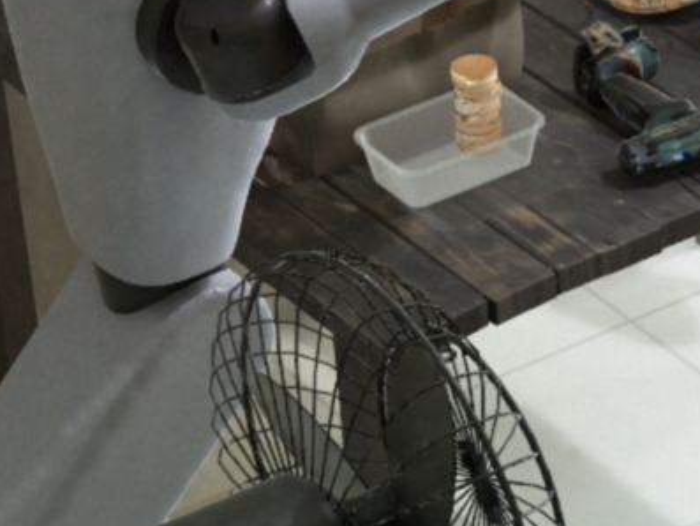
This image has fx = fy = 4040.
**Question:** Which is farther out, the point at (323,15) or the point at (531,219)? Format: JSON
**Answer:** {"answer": "point at (531,219)"}

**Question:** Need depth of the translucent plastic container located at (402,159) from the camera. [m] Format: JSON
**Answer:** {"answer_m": 4.18}

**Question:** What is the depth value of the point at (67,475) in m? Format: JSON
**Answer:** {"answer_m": 3.77}

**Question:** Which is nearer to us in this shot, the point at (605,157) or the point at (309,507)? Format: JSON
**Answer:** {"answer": "point at (309,507)"}

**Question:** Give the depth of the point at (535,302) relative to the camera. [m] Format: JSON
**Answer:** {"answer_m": 3.99}

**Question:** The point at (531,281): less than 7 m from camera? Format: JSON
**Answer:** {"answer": true}

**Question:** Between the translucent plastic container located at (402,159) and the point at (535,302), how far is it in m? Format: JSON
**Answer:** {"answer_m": 0.28}

